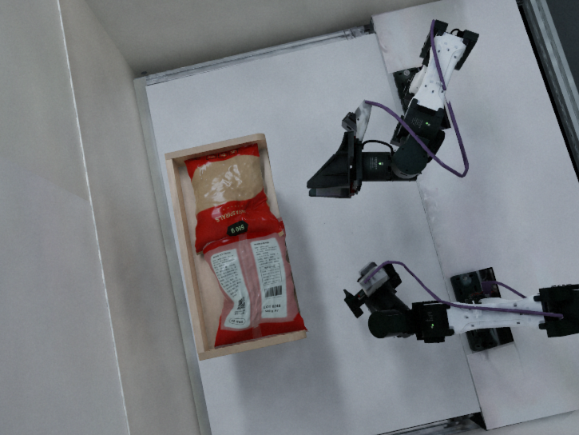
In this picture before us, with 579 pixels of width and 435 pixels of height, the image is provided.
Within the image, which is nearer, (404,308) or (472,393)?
(404,308)

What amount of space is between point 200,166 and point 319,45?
2.402 feet

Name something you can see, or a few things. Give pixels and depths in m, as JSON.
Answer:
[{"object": "red pasta bag", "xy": [259, 293], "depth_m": 0.977}]

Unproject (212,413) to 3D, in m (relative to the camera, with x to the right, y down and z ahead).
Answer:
(-0.204, 0.520, 1.394)

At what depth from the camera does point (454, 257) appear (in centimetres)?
144.9

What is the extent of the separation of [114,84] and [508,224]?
1.110m

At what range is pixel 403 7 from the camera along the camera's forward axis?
5.170 ft

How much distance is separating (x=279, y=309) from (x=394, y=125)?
767mm

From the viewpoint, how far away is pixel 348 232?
1.472 metres

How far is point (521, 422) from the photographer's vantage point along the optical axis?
1.383 m

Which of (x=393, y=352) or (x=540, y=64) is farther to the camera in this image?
(x=540, y=64)

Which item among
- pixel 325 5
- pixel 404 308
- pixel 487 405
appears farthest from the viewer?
pixel 325 5

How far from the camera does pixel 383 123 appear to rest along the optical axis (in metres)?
1.526

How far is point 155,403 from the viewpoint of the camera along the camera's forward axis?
3.485 feet

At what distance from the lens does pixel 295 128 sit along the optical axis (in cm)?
152.8

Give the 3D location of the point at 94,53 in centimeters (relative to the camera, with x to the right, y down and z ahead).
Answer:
(-45.2, -37.9, 120.6)

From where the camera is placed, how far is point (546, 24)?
62.47 inches

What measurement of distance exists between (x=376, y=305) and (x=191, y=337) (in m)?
0.531
